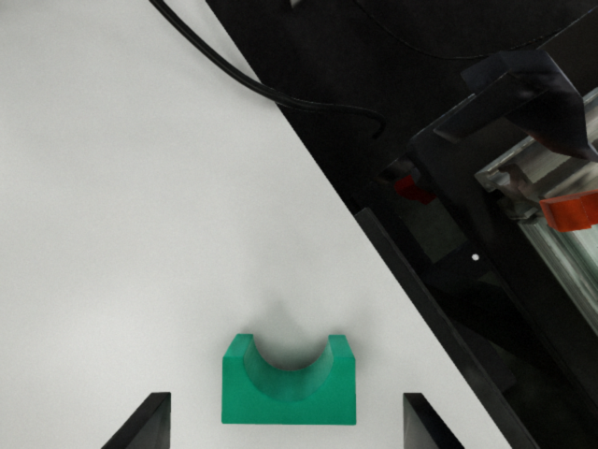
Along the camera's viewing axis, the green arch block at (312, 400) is 13.0 centimetres out.
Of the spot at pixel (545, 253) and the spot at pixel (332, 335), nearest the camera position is the spot at pixel (332, 335).
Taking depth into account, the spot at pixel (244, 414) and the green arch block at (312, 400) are 3.1 centimetres apart.
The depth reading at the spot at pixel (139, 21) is 16.7 centimetres.
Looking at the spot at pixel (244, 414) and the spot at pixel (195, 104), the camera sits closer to the spot at pixel (244, 414).
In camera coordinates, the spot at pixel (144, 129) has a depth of 16.6 centimetres.
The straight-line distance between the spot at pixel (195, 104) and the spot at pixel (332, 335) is 14.9 centimetres.
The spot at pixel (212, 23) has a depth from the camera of 16.7 centimetres.
